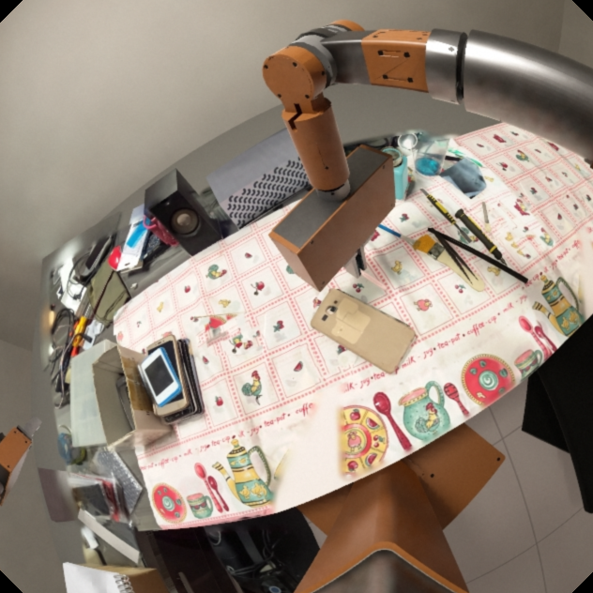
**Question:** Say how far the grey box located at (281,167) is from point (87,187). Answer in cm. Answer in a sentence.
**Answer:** My estimate is 93.7 centimeters.

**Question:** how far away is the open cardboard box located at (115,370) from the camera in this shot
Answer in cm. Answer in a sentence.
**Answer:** It's roughly 51.1 centimeters from the lens.

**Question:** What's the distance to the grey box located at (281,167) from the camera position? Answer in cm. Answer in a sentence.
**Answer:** The depth is 51.2 centimeters.

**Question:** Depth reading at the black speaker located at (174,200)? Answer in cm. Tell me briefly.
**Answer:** Close to 46.7 centimeters.

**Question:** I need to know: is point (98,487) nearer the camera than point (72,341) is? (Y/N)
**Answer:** Y

